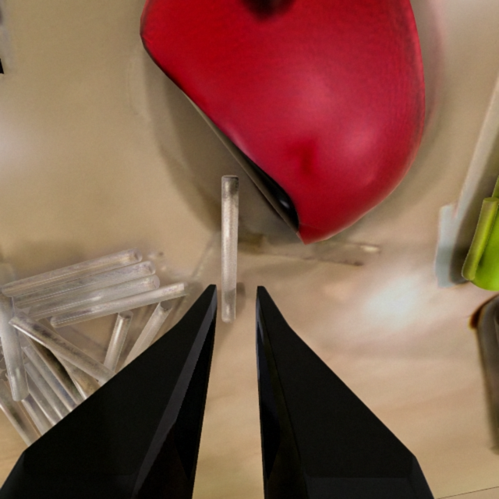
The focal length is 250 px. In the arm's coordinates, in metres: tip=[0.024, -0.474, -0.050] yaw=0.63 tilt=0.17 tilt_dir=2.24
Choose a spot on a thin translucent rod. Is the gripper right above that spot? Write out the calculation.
Thin translucent rod: pixel (231, 203)
Where the gripper would land: (237, 281)
Offset right in the picture ≈ -0.004 m
Offset up in the picture ≈ 0.041 m
Picture right, in the arm's axes = (cos(yaw), sin(yaw)) = (cos(0.63), sin(0.63)) = (0.808, 0.589)
Picture up, in the arm's axes = (-sin(yaw), cos(yaw)) = (-0.589, 0.808)
Move = offset right × picture right + offset up × picture up = -0.004 × (0.808, 0.589) + 0.041 × (-0.589, 0.808) = (-0.027, 0.031) m
Target = tip + move = (0.024, -0.474) + (-0.027, 0.031) = (-0.003, -0.443) m
Length of the move = √((-0.027)² + 0.031²) = 0.041 m
Lined up (within 0.02 m)? 0.041 ≥ 0.02, so no
